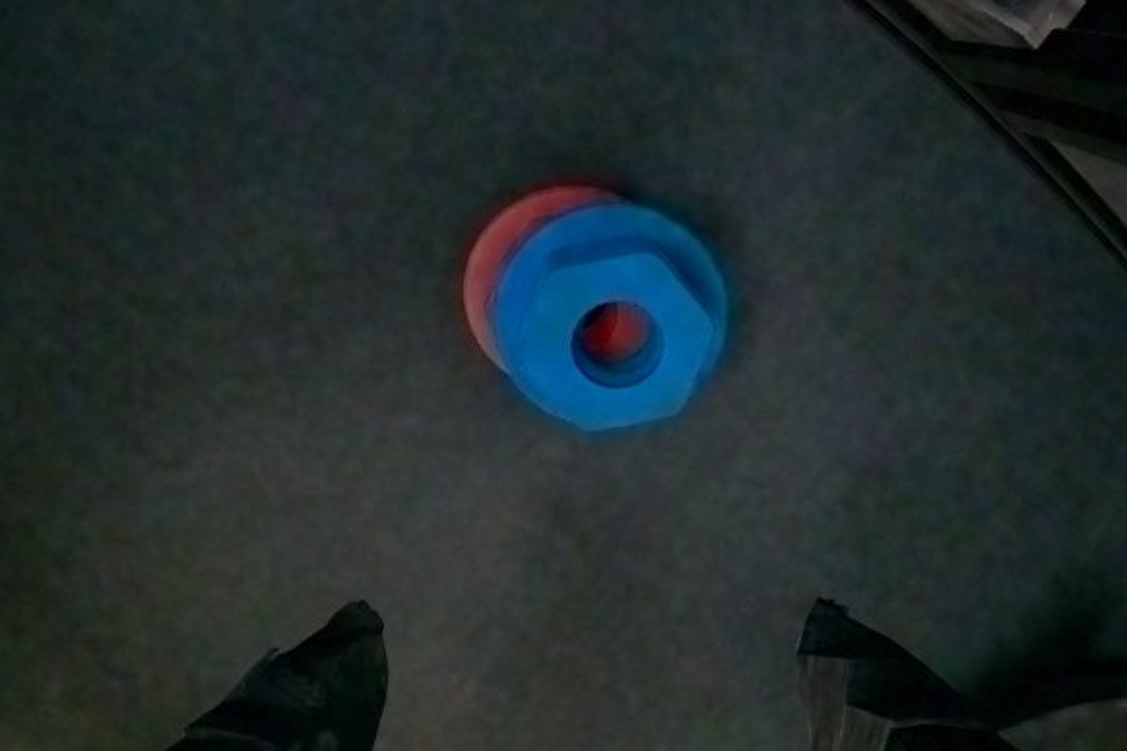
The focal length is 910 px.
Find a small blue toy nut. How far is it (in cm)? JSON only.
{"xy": [641, 266], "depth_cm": 11.4}
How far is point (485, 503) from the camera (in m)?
0.176
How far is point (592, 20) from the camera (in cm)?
13.1
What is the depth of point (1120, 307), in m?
0.157
